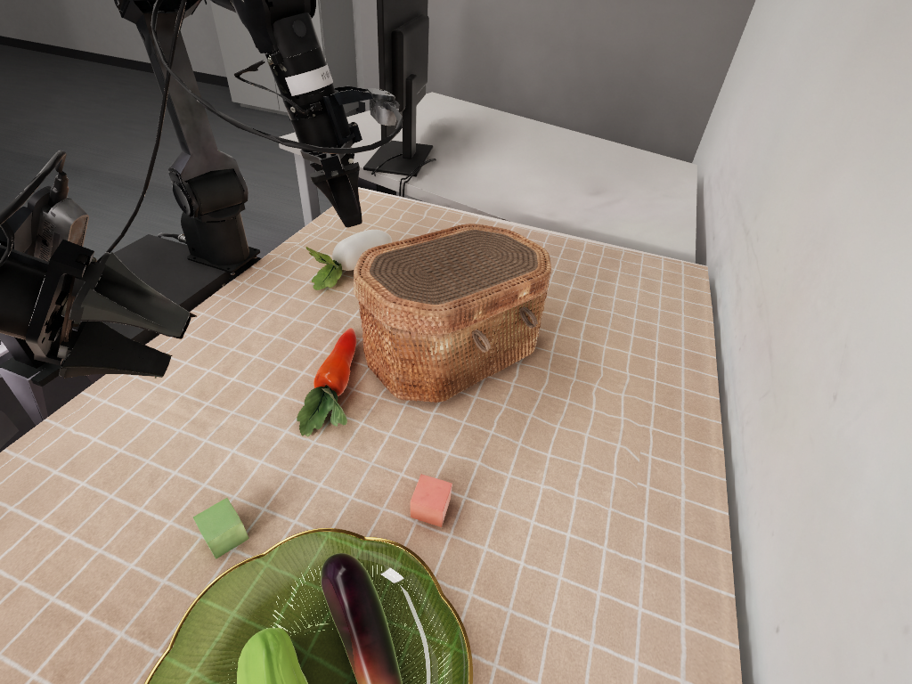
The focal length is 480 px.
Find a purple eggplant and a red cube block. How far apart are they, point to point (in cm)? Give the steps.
Purple eggplant: pixel (360, 623), depth ≈ 39.1 cm
Red cube block: pixel (432, 497), depth ≈ 49.5 cm
Difference in the image plane ≈ 8.8 cm
Depth difference = 49.5 - 39.1 = 10.4 cm
Total distance = √(difference in the image plane² + depth difference²) = √(8.8² + 10.4²) = 13.6 cm
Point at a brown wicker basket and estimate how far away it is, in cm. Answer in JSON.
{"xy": [435, 306], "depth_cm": 54.0}
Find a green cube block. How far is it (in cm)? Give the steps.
Pixel: (217, 520)
Edge pixels: (210, 507), (233, 548)
Size in the image = √((233 - 210)² + (548 - 507)²) = 47 px
Real size ≈ 4.7 cm
Depth = focal length · real size / size in the image = 480 · 4.7 / 47 = 48.0 cm
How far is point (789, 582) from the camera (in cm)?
43.0
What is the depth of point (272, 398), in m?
0.627
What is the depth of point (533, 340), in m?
0.703
